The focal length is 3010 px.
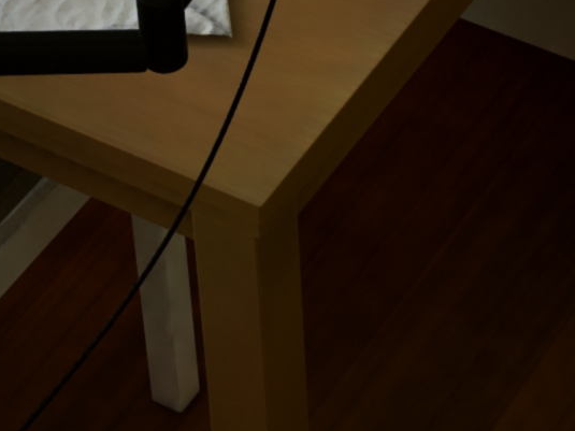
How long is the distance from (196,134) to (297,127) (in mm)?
72

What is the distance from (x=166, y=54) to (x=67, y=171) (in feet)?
1.707

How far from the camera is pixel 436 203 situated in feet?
10.169

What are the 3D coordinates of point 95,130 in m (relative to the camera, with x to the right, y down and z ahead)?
(-0.136, -0.060, 2.137)

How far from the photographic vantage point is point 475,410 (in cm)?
290.7

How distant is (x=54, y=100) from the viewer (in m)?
2.160

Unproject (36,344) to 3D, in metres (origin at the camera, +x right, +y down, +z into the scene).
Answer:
(-0.249, 0.128, 2.986)

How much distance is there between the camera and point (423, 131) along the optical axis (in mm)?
3172

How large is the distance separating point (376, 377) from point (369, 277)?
0.434 feet

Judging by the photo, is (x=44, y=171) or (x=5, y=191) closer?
(x=44, y=171)

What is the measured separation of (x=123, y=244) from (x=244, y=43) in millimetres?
906

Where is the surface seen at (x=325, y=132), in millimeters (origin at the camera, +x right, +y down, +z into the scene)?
(27, -59, 2132)

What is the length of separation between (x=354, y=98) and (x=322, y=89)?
0.076 feet

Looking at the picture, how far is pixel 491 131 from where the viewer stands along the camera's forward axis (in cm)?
316.9

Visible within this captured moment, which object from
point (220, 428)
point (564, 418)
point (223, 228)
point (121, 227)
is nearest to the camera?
point (223, 228)

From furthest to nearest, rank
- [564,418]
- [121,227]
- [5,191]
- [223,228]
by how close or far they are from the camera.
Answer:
1. [121,227]
2. [564,418]
3. [5,191]
4. [223,228]

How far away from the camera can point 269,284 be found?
216.6cm

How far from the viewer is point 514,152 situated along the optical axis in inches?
123.89

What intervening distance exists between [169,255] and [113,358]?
24.1 cm

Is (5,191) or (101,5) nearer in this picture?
(101,5)

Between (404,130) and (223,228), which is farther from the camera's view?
(404,130)

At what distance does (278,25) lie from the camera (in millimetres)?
2205

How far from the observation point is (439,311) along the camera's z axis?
9.833 ft
